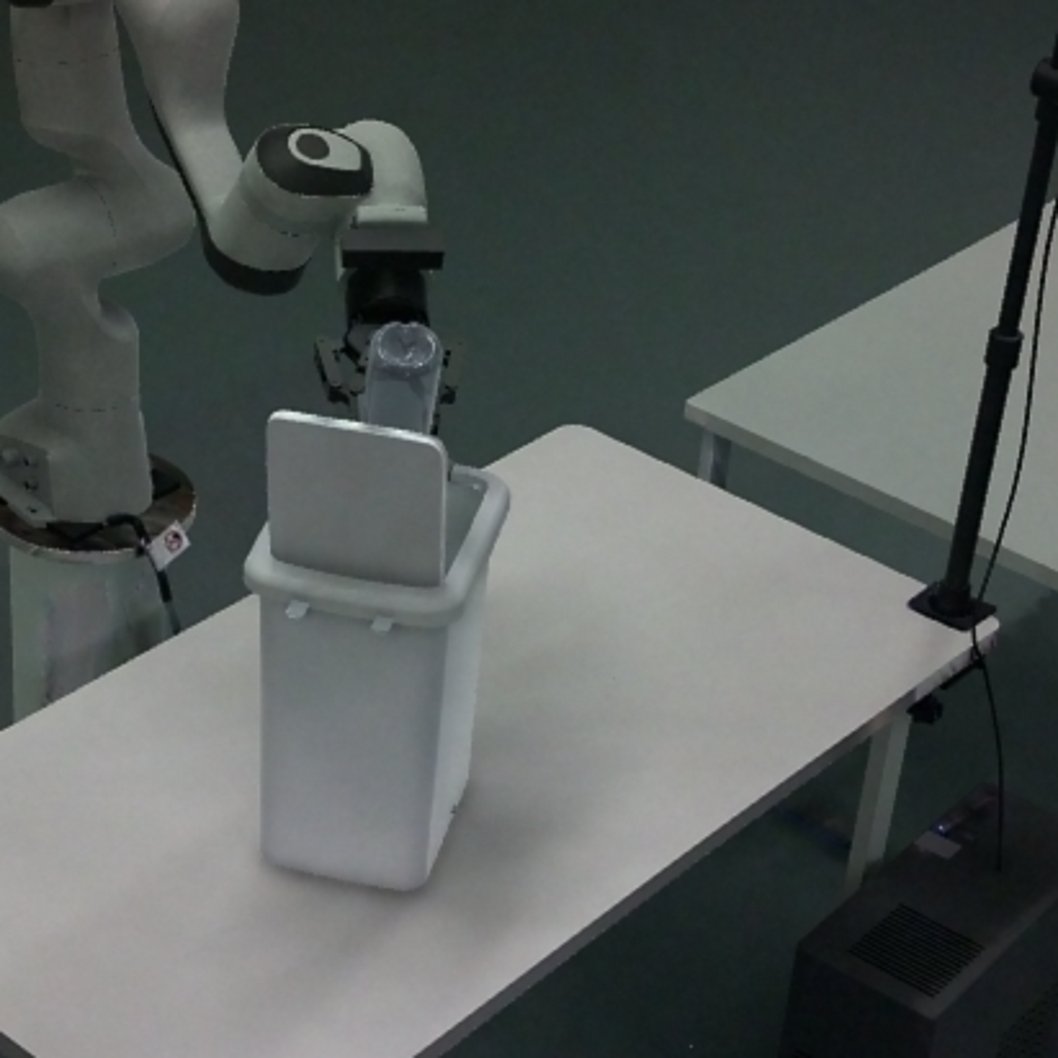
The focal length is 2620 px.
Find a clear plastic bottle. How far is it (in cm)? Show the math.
Location: (392, 389)
Edges: (366, 370), (437, 381)
Apparent size = √((437 - 366)² + (381 - 370)²) = 72 px
True size ≈ 6.1 cm
Distance = focal length × true size / apparent size = 2620 × 6.1 / 72 = 222.0 cm
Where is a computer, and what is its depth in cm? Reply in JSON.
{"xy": [925, 974], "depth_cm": 287.5}
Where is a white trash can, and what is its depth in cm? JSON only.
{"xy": [384, 737], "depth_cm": 233.6}
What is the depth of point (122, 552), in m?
2.92
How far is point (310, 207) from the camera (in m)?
2.38
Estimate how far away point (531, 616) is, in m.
2.84
